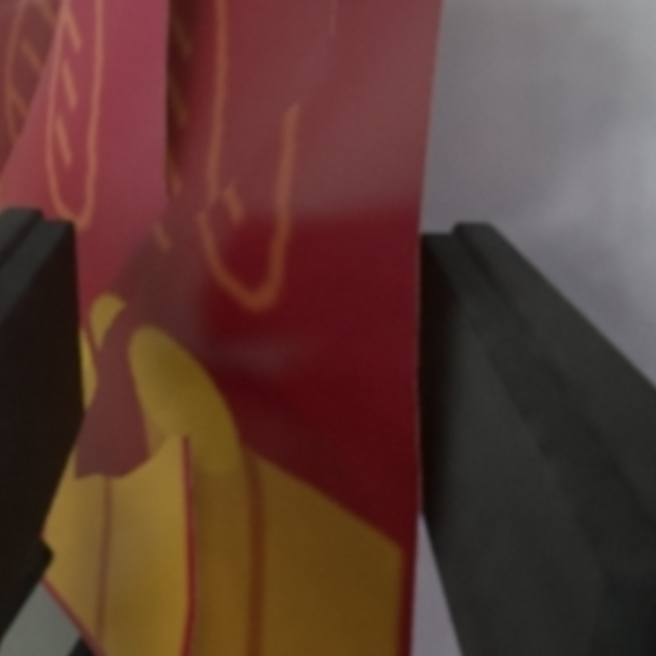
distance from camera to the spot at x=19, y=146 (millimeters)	97
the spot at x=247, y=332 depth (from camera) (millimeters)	67
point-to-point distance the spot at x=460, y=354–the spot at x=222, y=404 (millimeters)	29
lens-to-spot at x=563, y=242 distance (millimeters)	79
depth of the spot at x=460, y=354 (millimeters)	58
